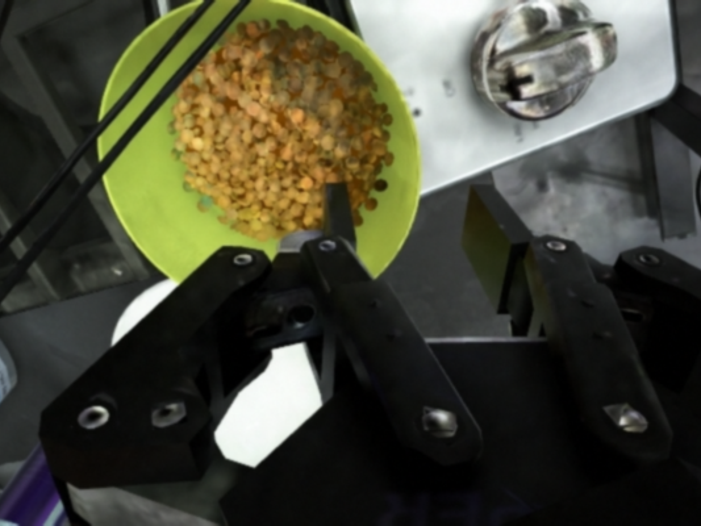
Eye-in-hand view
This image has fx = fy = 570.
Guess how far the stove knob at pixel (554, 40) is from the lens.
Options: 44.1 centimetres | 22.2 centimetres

22.2 centimetres

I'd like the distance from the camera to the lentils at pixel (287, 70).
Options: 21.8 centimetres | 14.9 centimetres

21.8 centimetres

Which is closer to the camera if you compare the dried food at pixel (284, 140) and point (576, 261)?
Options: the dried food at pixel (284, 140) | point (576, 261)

point (576, 261)

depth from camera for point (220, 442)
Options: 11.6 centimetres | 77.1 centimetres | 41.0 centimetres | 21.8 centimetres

41.0 centimetres

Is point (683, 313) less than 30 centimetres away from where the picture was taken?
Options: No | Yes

Yes

